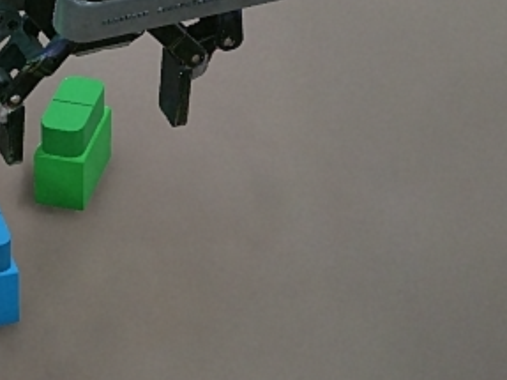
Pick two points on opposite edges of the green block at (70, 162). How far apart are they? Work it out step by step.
Physical size ≈ 8.2 cm
Edge pixels: (63, 208), (85, 78)
Size in pixels = √((85 - 63)² + (208 - 78)²) = 132 px
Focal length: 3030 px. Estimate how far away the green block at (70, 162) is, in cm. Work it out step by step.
Distance from the camera = focal length · physical size / size in pixels = 3030 · 8.2 / 132 = 188.2 cm
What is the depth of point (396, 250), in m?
1.815
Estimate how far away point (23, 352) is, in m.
1.735
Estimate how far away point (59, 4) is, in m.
1.389
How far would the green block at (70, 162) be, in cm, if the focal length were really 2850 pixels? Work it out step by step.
Distance from the camera = focal length · physical size / size in pixels = 2850 · 8.2 / 132 = 177.0 cm
